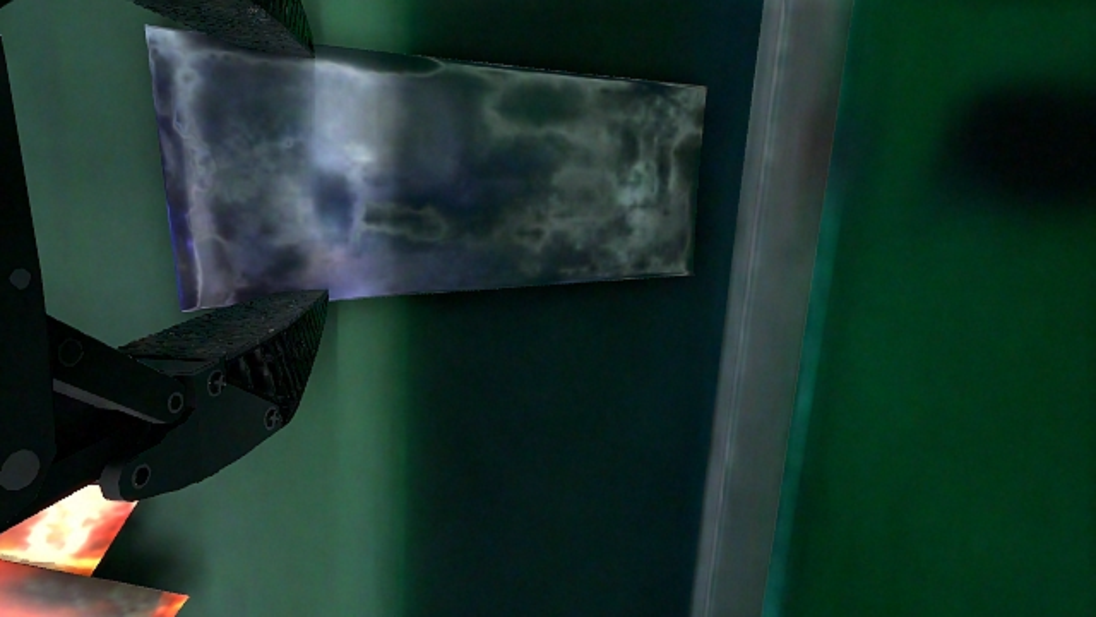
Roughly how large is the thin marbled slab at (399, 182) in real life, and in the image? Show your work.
Physical size ≈ 19.0 cm
Edge pixels: (162, 167), (696, 202)
Size in the image = √((696 − 162)² + (202 − 167)²) = 535 px
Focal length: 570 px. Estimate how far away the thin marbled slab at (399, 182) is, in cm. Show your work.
Distance = focal length × physical size ÷ size in the image = 570 × 19.0 ÷ 535 = 20.2 cm
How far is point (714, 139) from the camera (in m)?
0.251
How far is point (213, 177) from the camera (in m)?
0.166
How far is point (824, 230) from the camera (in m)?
0.291
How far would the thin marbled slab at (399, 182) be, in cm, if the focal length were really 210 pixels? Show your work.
Distance = focal length × physical size ÷ size in the image = 210 × 19.0 ÷ 535 = 7.5 cm
